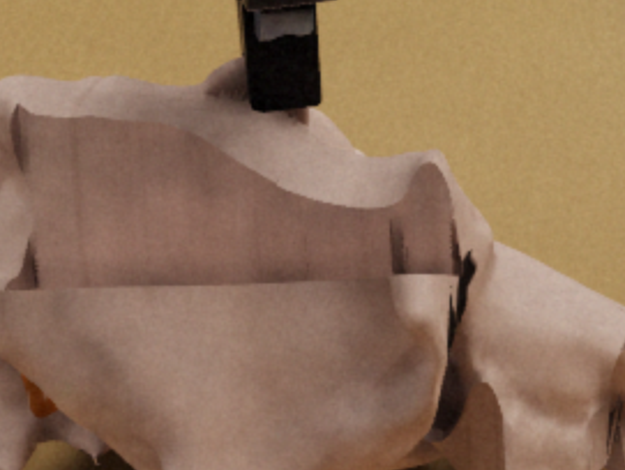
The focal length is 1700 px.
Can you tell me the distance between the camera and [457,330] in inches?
18.99

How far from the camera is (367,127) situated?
88.3cm

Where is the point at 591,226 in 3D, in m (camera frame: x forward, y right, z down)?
(0.778, 0.129, -0.004)

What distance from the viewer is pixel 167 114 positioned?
498mm

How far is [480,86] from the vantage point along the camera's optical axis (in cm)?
91.9

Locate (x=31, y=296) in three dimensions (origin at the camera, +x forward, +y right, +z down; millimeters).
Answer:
(464, -76, 17)

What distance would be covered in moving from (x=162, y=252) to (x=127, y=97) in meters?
0.047

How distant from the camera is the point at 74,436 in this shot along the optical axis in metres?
0.571

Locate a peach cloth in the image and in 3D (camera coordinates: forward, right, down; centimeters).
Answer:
(155, 344), at (45.6, -4.2, 2.9)

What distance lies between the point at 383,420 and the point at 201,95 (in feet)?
0.418

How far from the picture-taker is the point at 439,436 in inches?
19.91

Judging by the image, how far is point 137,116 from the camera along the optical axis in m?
0.499

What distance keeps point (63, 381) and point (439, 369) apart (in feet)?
0.335

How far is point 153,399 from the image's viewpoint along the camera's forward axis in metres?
0.456
